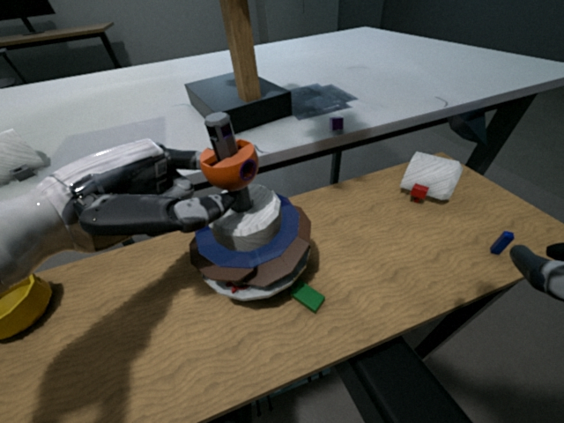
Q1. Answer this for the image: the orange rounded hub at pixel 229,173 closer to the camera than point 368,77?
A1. Yes

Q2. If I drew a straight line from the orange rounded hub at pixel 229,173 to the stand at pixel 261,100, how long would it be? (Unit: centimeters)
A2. About 23.9 centimetres

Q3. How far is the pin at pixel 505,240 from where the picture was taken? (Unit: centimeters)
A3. About 27.2 centimetres

